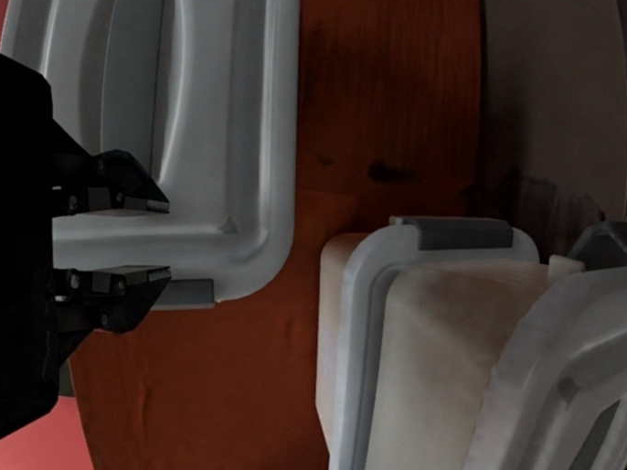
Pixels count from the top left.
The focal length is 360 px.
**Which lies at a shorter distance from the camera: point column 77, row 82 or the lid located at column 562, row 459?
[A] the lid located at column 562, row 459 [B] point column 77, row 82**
A

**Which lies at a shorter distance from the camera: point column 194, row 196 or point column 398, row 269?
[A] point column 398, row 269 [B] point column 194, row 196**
B

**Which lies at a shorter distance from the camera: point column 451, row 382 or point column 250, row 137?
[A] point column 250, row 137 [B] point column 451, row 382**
B

